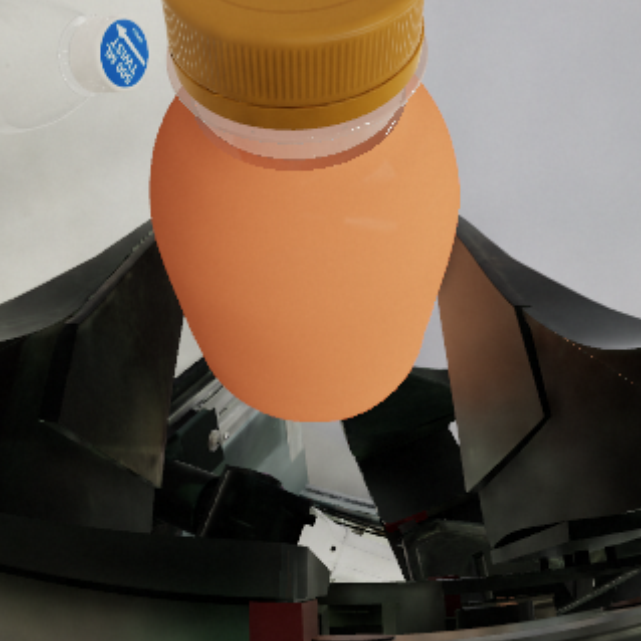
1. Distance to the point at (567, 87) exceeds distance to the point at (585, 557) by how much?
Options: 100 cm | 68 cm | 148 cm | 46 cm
46 cm
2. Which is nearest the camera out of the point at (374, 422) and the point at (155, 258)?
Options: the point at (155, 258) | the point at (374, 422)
the point at (155, 258)
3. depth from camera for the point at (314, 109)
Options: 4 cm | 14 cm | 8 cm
8 cm
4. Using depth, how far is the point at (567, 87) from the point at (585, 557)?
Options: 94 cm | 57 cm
57 cm
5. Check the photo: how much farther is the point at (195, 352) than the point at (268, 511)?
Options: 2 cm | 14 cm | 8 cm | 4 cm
14 cm
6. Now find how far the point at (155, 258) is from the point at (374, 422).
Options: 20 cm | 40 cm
20 cm
